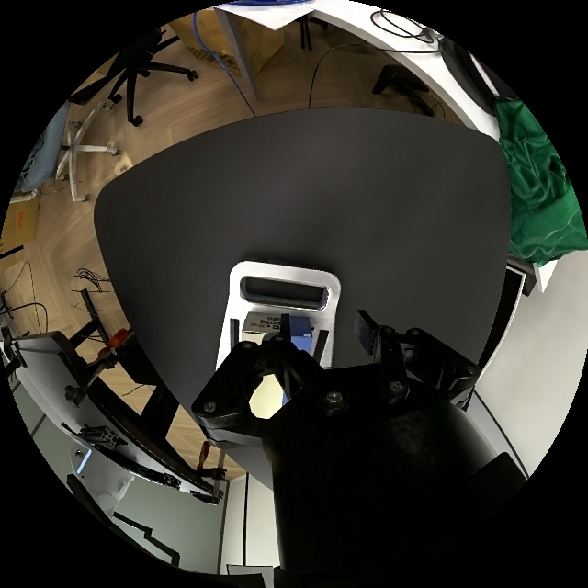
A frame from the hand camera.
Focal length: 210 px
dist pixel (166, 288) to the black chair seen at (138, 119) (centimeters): 119.7
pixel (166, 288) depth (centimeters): 24.7
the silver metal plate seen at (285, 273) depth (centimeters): 22.0
